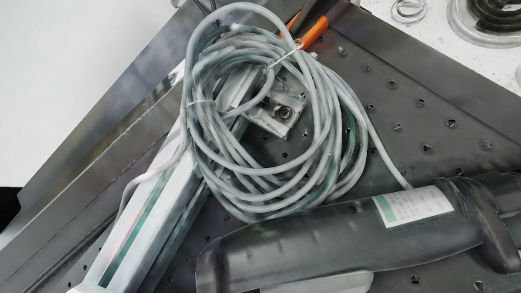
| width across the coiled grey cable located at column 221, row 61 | 11.3 cm |
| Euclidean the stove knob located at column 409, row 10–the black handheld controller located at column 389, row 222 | 36.3 cm |
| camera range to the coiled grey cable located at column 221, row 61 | 14.2 cm |
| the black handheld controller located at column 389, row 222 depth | 11.5 cm |
